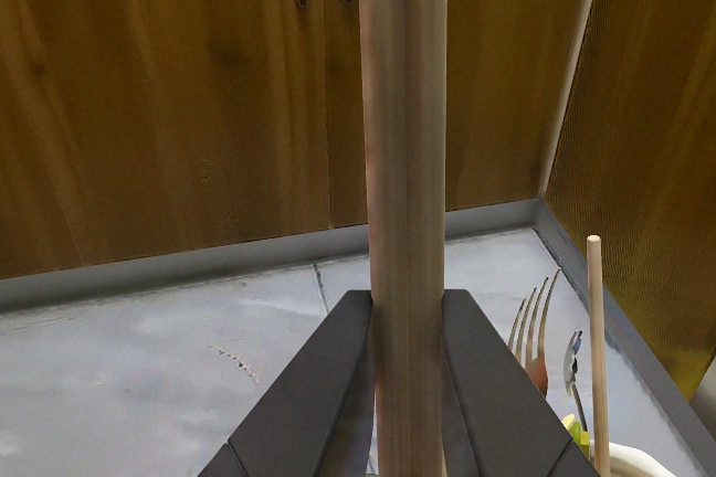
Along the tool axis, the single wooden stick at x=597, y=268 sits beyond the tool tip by 110 mm.
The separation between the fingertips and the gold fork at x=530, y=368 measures 152 mm.
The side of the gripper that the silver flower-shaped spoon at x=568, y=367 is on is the right.
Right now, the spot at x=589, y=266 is 150 mm from the gripper tips.
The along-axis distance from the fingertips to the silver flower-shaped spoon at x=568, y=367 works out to 105 mm.
